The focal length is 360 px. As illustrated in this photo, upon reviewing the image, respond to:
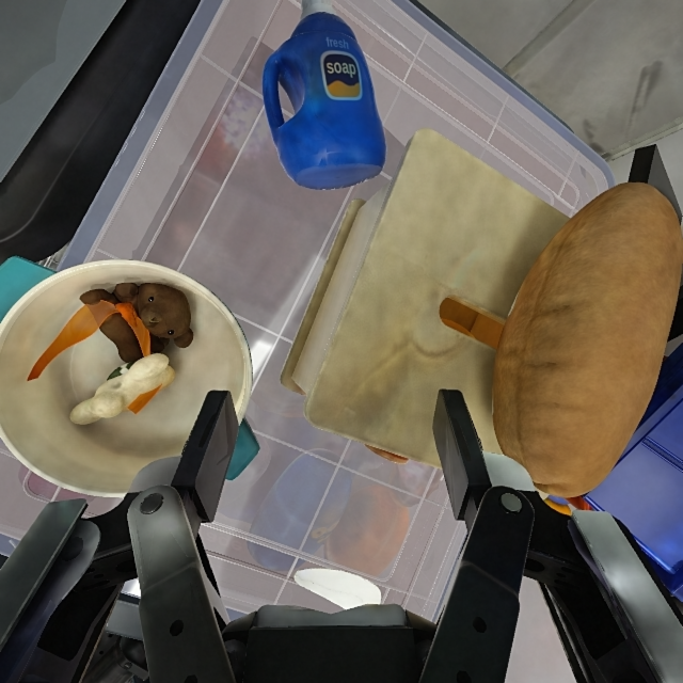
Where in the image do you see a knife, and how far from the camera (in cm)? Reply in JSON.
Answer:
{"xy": [338, 584], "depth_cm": 28.2}

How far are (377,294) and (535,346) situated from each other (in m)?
0.07

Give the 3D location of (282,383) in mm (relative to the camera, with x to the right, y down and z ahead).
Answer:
(-42, 30, 258)

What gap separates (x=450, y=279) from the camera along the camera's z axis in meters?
0.18

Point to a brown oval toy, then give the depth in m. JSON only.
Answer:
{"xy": [588, 333], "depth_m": 0.135}

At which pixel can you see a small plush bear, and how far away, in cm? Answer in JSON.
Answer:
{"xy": [139, 317], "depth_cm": 22.1}

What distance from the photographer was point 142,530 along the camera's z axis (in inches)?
3.29

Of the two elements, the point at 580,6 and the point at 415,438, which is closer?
the point at 415,438

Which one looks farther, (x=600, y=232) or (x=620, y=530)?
(x=600, y=232)

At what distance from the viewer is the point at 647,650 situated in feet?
0.22

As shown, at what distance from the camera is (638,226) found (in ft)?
0.46

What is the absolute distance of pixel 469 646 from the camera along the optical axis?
6.3 cm

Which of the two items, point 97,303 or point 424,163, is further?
point 97,303

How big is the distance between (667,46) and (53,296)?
1308 millimetres

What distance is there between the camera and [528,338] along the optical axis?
0.15m

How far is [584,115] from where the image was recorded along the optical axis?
1098mm

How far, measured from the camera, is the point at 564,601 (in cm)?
9.0

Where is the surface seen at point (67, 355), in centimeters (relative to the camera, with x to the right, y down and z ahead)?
(-17.4, 0.9, 23.1)

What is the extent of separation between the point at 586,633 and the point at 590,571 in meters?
0.02

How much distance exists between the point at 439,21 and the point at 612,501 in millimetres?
554
